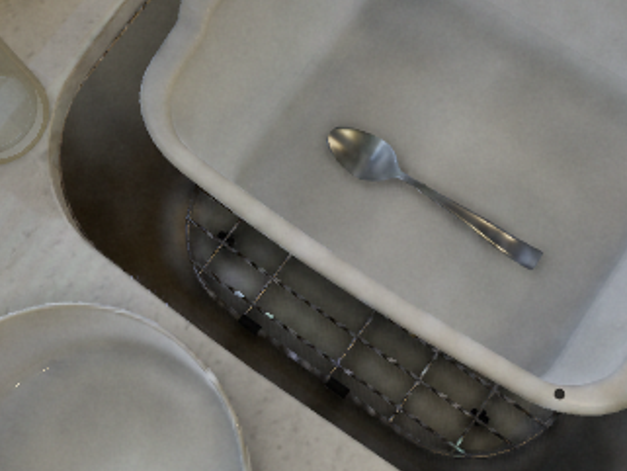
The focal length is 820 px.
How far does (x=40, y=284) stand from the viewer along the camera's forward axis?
0.467m

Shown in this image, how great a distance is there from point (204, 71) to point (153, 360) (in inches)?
8.46

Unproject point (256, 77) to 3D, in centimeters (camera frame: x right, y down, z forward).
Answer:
(-4.3, -12.0, 63.0)

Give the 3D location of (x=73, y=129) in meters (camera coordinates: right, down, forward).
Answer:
(-0.159, -0.070, 0.552)

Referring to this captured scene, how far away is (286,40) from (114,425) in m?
0.334

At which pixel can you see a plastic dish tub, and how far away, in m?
(360, 65), 0.683 m

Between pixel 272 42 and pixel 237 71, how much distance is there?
4.3cm

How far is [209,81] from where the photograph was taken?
574 mm

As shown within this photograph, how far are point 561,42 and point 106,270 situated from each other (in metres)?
0.423

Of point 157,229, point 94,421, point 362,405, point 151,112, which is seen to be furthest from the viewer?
point 157,229

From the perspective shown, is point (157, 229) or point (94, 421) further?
point (157, 229)

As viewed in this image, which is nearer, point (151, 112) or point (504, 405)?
point (151, 112)

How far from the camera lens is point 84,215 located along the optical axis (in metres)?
0.548

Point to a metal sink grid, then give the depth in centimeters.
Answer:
(219, 239), 69.2 centimeters

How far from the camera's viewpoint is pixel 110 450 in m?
0.434

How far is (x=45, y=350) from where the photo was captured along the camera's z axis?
1.434 ft

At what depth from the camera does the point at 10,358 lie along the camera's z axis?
42.6 centimetres

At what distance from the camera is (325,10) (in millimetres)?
667

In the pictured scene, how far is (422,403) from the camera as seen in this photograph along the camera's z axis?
0.661 m
